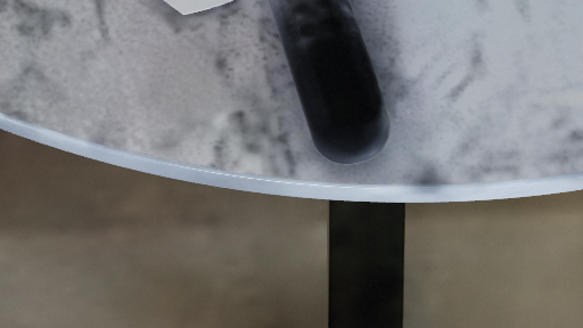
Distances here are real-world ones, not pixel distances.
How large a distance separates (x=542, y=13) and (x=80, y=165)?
822mm

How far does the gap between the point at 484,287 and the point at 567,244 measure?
78 millimetres

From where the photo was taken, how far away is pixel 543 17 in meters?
1.141

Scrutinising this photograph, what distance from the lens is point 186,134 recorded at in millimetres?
1115

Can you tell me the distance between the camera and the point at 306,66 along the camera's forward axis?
1.108 metres

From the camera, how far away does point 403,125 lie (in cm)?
111.8

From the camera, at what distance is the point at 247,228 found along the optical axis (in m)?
1.882

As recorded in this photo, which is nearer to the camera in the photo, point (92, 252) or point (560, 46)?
point (560, 46)

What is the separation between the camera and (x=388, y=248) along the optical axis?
1.766m

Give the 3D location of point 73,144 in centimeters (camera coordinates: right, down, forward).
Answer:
(-10.5, -1.0, 111.8)

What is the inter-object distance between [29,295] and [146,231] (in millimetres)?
108

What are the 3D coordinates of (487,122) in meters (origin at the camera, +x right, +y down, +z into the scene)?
(0.095, -0.020, 1.118)

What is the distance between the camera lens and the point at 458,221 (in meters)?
1.883

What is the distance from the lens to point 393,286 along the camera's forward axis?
177.5cm

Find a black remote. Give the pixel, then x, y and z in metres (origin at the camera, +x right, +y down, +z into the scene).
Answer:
(322, 59), at (0.015, -0.050, 1.108)

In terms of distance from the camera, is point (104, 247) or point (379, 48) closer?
point (379, 48)

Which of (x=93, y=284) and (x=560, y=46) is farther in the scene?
(x=93, y=284)

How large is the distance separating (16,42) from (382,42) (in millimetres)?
179
